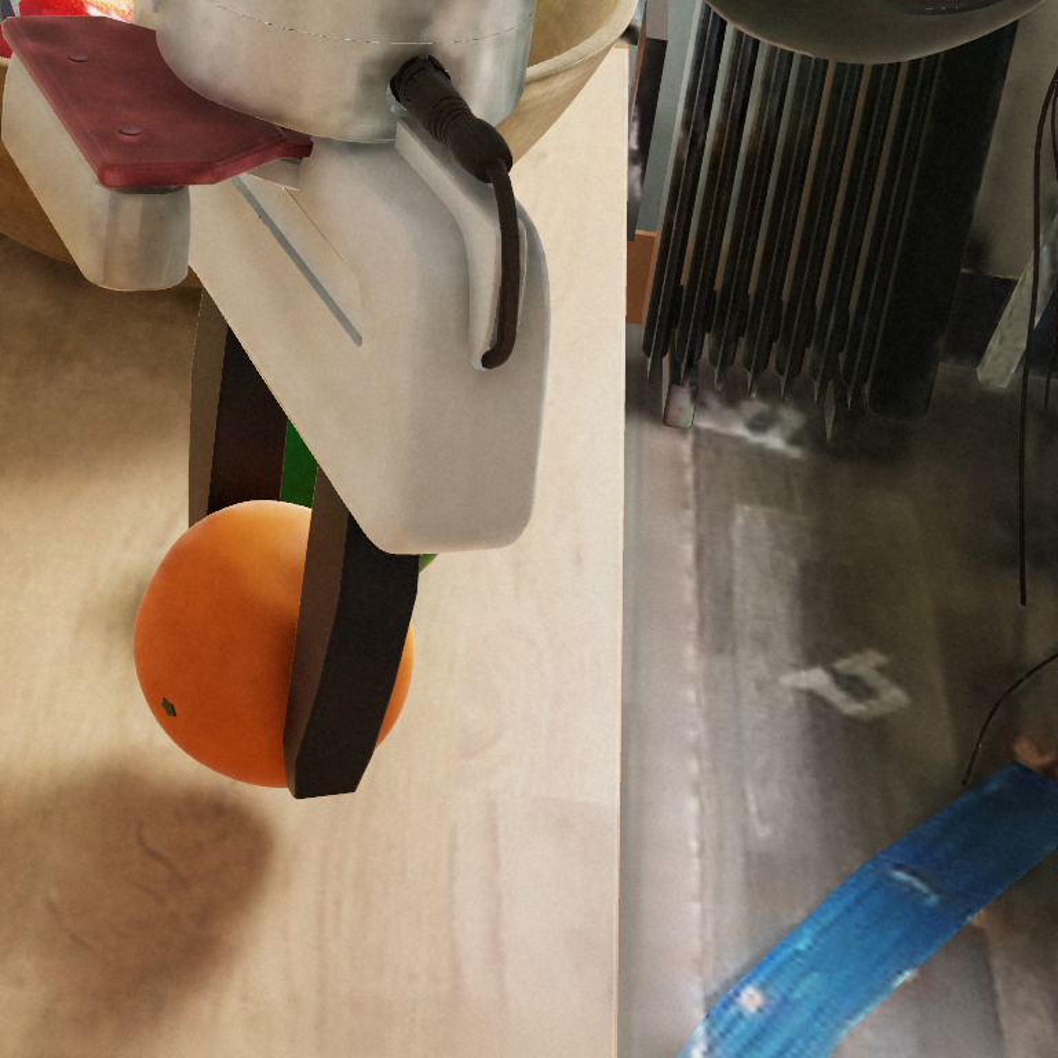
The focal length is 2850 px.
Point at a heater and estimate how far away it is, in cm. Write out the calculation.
Location: (867, 189)
Endpoints: (664, 191), (966, 243)
Size in pixels = √((966 − 664)² + (243 − 191)²) = 306 px
Real size ≈ 28.3 cm
Distance from the camera = focal length × real size ÷ size in pixels = 2850 × 28.3 ÷ 306 = 263.6 cm
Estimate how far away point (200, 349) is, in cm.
75.4
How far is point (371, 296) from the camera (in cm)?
61.2
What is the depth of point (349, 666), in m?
0.68
